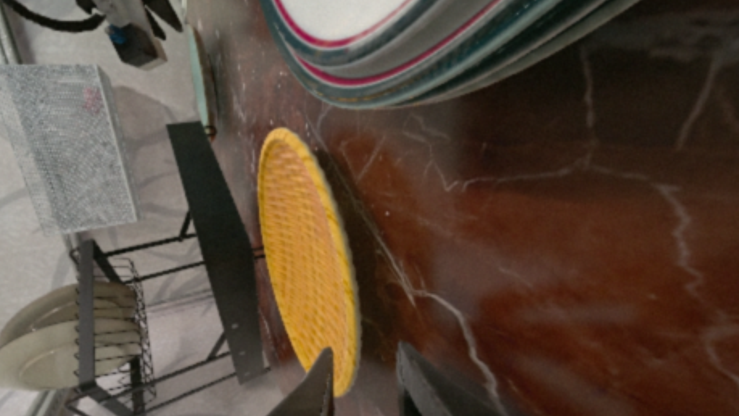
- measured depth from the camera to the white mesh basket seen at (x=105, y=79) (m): 0.689
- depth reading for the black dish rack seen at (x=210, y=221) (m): 0.332
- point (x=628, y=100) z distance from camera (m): 0.071
